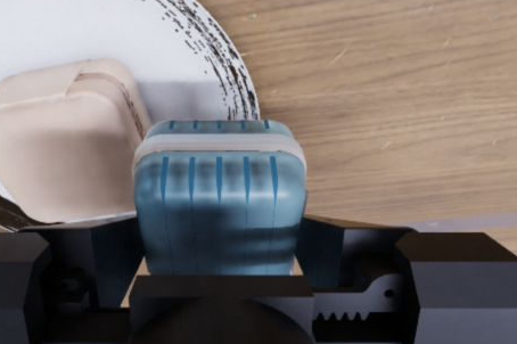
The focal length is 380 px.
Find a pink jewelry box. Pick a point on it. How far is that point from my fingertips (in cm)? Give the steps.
Where the fingertips would meet: pixel (223, 219), depth ≈ 20.6 cm
Pink jewelry box: pixel (92, 129), depth ≈ 22.3 cm
Ahead = object depth - fingertip depth = 22.3 - 20.6 = 1.7 cm
Right of the fingertips ≈ -7.7 cm
Down from the fingertips ≈ -5.0 cm
Total distance = sqrt(ahead^2 + right^2 + down^2) = sqrt(1.7^2 + (-7.7)^2 + (-5.0)^2) = 9.3 cm
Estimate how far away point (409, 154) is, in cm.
30.2
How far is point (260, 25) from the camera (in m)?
0.24
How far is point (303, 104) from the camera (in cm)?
27.3
